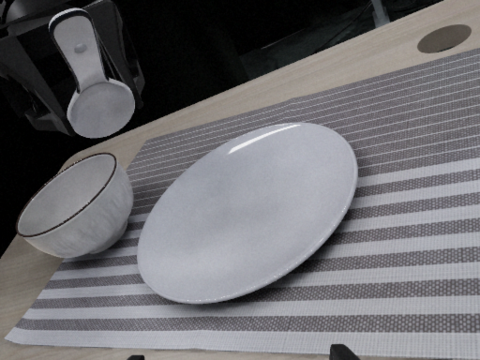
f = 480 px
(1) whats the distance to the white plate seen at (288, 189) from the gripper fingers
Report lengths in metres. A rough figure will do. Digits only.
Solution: 0.29
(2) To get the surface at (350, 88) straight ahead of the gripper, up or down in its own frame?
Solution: down
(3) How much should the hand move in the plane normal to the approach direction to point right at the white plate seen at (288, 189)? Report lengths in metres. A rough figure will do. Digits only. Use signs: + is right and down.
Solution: 0.04, 0.08
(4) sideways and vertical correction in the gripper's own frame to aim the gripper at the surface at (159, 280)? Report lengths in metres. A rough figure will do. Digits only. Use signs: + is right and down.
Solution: -0.06, 0.14
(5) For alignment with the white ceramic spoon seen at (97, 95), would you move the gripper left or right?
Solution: left
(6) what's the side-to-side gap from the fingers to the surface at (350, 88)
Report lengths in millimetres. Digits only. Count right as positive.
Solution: 116
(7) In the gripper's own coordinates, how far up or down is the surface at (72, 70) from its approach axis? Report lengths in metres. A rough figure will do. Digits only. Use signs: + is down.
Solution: -0.04
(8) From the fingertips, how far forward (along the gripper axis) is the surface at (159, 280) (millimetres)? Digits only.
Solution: 233
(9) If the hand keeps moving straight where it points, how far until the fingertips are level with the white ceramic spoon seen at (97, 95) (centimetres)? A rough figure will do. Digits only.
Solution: 20
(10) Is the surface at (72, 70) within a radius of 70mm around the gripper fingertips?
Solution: No.
